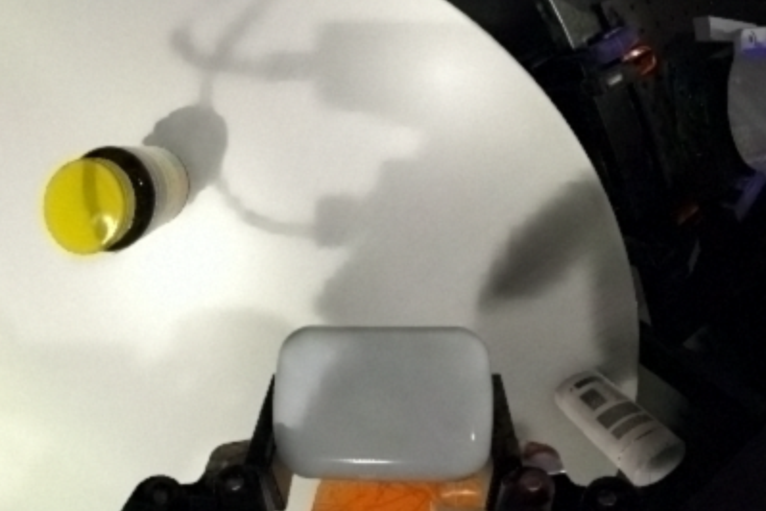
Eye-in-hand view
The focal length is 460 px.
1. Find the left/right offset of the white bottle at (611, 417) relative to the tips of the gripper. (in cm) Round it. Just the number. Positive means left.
-16
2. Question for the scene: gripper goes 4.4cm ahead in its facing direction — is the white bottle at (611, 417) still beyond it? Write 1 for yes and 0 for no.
1
